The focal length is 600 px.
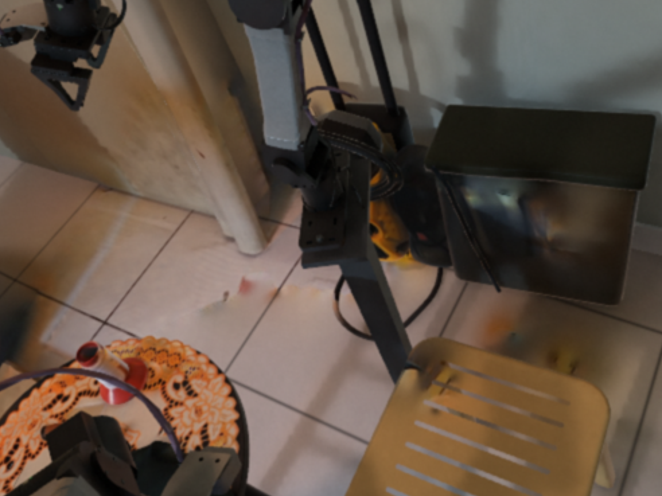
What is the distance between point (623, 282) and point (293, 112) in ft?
3.17

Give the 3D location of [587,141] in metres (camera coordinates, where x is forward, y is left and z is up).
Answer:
(1.177, -0.510, 0.212)

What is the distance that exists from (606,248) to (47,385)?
109.7cm

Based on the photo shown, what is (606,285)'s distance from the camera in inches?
54.32

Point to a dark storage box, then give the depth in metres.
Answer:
[541,184], 1.210 metres

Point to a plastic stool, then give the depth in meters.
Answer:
(423, 364), 1.042 meters

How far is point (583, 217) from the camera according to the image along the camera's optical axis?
1.23 meters

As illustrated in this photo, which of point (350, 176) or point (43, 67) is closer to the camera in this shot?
point (43, 67)

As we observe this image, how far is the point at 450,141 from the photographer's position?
50.83 inches

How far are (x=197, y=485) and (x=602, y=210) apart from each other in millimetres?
952

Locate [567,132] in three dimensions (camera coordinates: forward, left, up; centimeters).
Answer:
(120.7, -48.1, 23.6)

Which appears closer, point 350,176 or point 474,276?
point 350,176

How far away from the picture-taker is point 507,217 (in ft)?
4.35

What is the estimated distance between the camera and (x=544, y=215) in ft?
4.19

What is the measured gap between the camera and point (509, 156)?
1214 mm

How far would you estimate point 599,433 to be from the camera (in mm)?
890

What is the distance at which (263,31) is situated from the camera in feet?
2.25

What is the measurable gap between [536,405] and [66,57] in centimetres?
83.3

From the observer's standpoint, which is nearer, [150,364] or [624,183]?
[150,364]
